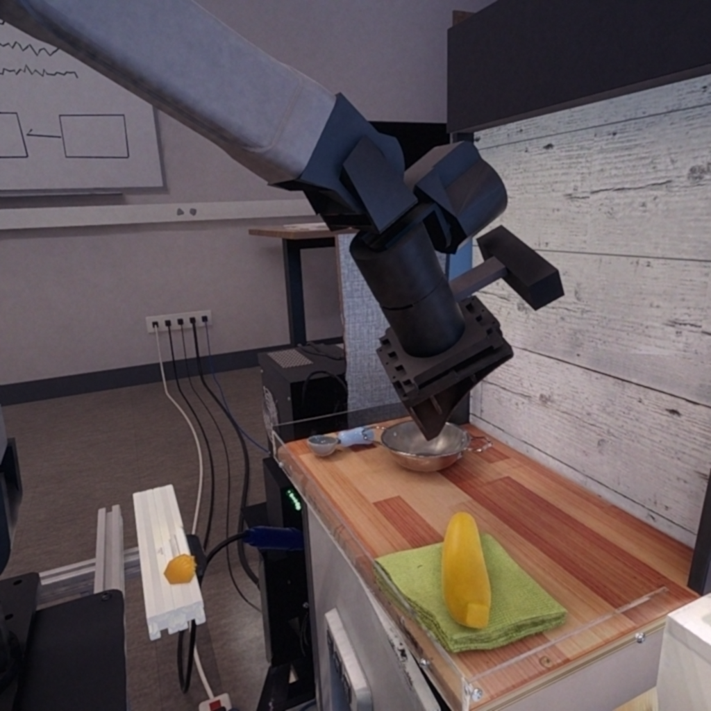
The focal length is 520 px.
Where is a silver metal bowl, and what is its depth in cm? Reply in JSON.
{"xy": [412, 456], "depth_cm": 53.3}
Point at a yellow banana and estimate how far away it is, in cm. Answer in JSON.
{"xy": [471, 583], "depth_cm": 33.5}
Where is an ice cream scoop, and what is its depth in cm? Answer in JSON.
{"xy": [325, 448], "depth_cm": 58.5}
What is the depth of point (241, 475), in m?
1.67
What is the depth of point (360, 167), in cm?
32.3
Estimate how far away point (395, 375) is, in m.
0.43
